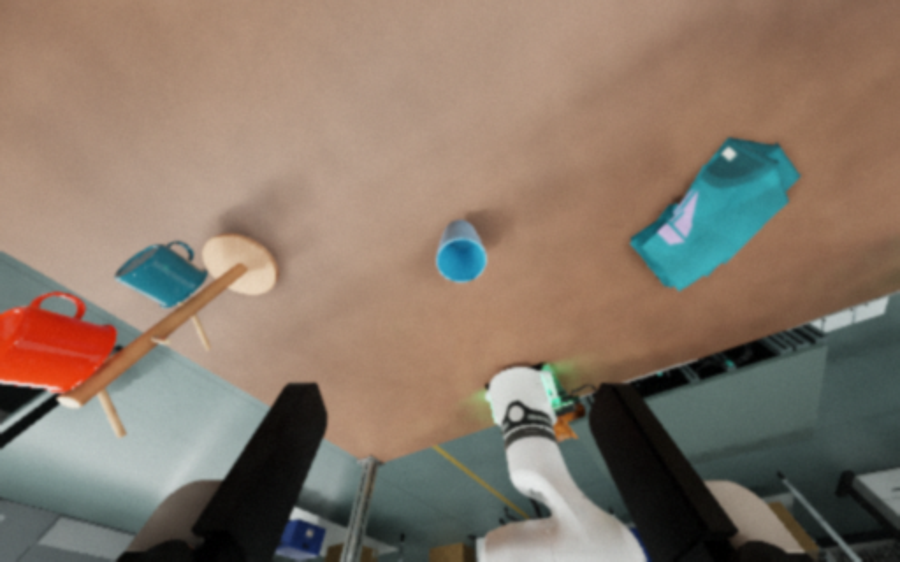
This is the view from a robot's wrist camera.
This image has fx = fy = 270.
gripper aperture needed for the blue cup?
80 mm
Given the blue mug at <152, 273> and the red mug at <48, 352>, return the one farther from the camera.
the blue mug
